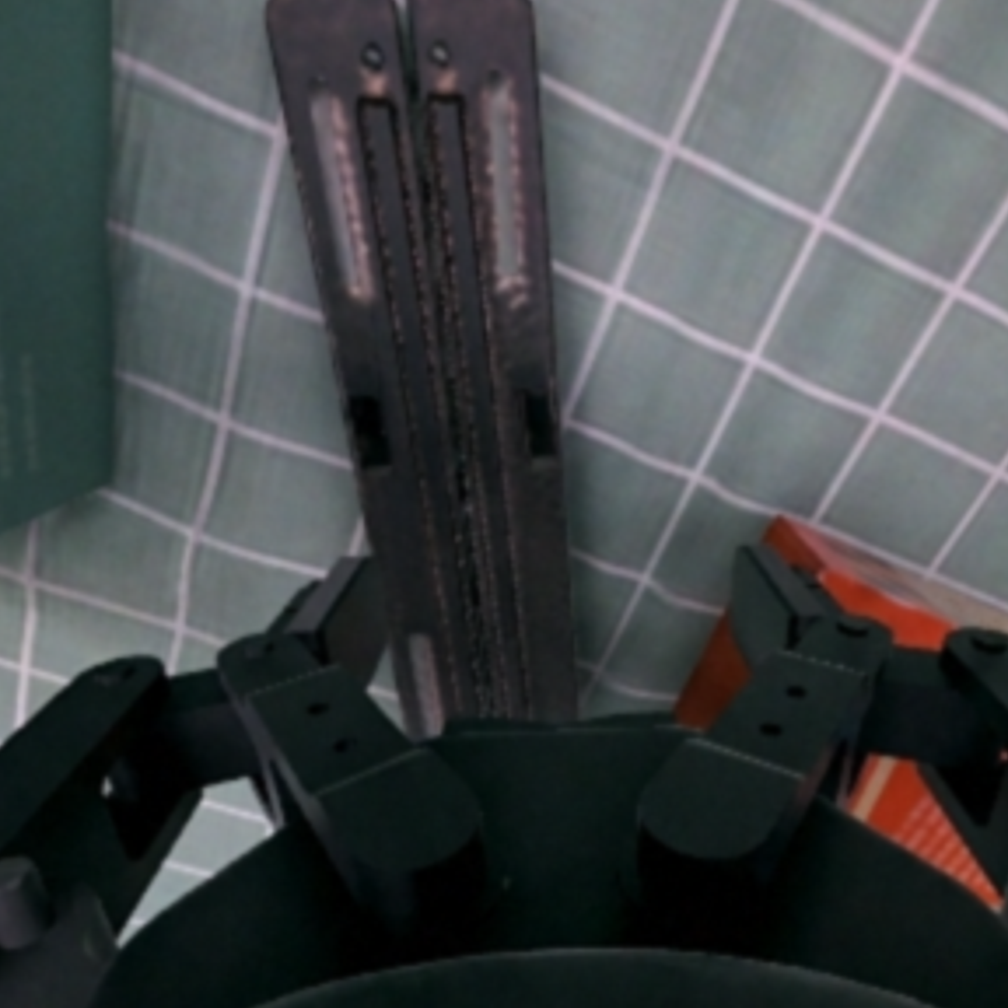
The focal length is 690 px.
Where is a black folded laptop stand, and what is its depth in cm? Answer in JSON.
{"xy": [407, 477], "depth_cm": 20.1}
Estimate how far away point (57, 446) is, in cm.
18.4
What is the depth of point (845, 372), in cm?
20.7
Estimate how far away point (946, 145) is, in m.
0.18
